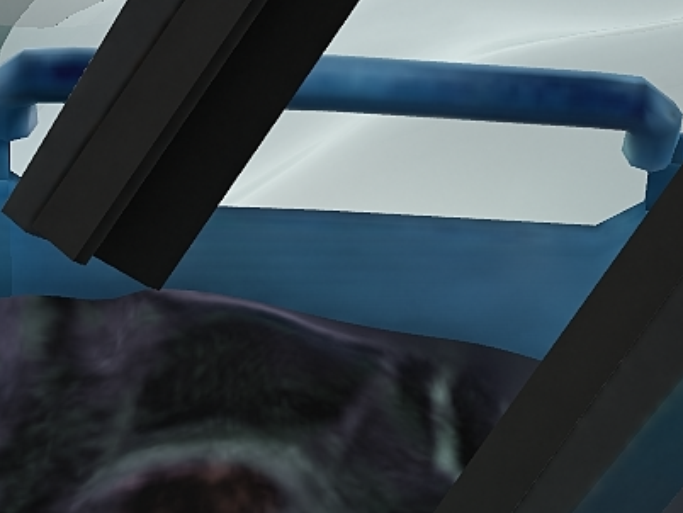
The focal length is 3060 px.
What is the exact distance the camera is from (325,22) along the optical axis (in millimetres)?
364

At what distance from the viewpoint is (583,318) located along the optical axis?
1.063 feet

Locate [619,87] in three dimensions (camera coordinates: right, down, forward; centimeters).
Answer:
(4.6, -2.8, 51.2)

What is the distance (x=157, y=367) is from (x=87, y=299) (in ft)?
0.062

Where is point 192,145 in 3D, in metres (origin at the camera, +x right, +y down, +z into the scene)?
(-0.018, -0.013, 0.364)

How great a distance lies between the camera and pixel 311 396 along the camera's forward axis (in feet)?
1.698

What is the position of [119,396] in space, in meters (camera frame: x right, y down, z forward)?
(-0.038, 0.024, 0.520)

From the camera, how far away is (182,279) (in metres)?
0.541

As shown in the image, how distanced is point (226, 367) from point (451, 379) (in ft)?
0.132

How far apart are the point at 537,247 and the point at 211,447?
70mm

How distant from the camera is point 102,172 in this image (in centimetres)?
35.5

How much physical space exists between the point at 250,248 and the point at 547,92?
0.062 meters

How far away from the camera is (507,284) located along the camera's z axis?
1.771ft

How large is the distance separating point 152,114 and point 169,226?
0.019 m

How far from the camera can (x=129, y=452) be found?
512 mm

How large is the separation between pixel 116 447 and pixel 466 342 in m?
0.066

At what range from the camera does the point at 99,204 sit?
0.354 metres

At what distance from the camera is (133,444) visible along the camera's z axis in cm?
51.3
